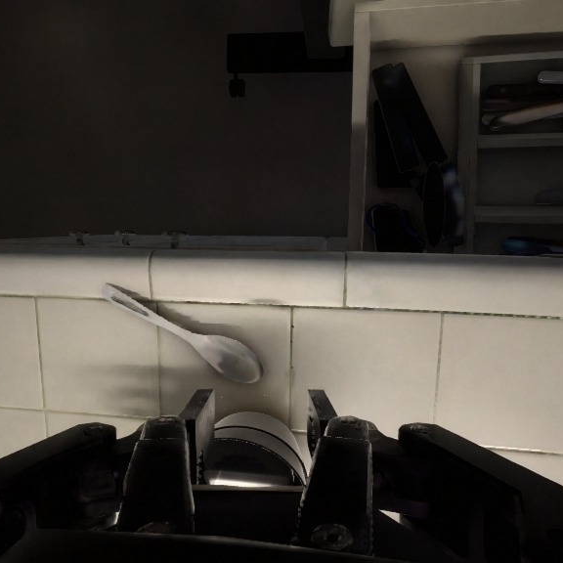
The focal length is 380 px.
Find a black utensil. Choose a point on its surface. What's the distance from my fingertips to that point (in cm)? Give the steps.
Where the fingertips would meet: pixel (260, 414), depth: about 15.5 cm
Black utensil: pixel (446, 187), depth: about 40.4 cm
Ahead = object depth - fingertip depth = 40.4 - 15.5 = 24.9 cm
Right of the fingertips: about 19.2 cm
Down from the fingertips: about -15.5 cm
Distance = sqrt(ahead^2 + right^2 + down^2) = sqrt(24.9^2 + 19.2^2 + (-15.5)^2) = 35.1 cm
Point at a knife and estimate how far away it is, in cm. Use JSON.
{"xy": [513, 119], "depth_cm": 39.0}
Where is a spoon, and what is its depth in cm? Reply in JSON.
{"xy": [222, 361], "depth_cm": 30.5}
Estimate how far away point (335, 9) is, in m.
0.36
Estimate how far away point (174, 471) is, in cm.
7.2
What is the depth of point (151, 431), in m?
0.10
